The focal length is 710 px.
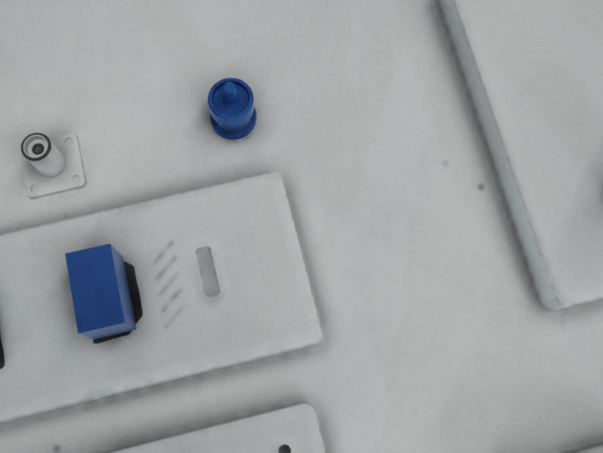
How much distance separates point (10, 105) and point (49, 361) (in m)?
0.082

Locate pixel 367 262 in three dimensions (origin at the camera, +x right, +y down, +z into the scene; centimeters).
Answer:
(1.9, 1.1, 21.0)

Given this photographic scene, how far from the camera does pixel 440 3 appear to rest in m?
0.229

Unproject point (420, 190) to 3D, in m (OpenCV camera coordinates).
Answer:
(0.036, -0.011, 0.216)

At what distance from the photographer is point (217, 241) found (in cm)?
20.1

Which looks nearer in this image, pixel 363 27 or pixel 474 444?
pixel 474 444

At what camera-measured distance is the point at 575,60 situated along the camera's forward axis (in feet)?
0.701

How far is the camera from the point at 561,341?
0.206 m

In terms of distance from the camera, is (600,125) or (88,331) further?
(600,125)

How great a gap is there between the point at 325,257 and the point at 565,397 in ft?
0.256

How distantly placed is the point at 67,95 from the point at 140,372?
0.090 m

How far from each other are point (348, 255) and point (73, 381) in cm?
8.5

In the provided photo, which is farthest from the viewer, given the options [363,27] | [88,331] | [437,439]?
[363,27]

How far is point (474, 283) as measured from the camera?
21.0 centimetres

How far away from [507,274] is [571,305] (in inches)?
0.76

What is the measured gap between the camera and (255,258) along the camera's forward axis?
20.0 cm

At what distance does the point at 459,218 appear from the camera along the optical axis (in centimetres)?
21.4

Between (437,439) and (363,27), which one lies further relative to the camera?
(363,27)

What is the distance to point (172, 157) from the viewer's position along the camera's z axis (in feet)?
0.708

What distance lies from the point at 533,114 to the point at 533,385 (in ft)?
0.255

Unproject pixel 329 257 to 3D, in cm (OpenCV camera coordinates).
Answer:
(0.8, 0.9, 21.0)

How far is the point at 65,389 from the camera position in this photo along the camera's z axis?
0.189m

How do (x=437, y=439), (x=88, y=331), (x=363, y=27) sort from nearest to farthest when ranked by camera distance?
(x=88, y=331)
(x=437, y=439)
(x=363, y=27)
